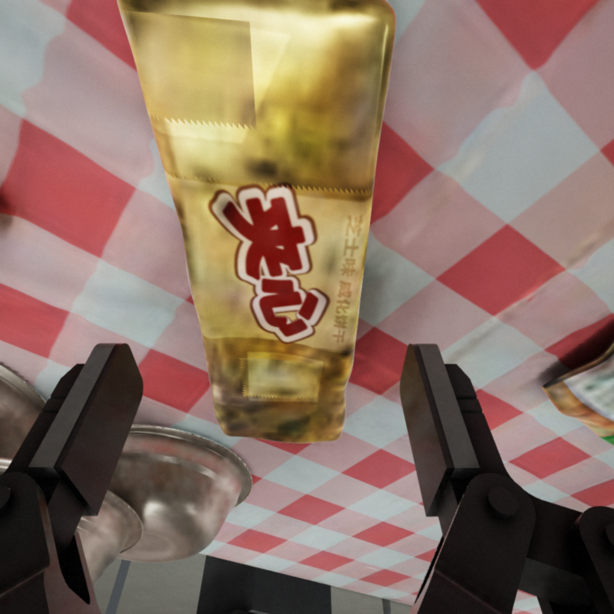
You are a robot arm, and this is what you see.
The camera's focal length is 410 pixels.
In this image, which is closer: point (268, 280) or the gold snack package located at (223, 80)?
The gold snack package located at (223, 80)
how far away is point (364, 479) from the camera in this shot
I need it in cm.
Around 30.3cm
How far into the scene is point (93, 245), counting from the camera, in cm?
Around 17.3cm
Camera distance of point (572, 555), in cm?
Around 7.4cm
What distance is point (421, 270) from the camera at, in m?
Around 0.181m
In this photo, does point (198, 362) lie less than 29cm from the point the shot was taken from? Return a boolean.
True
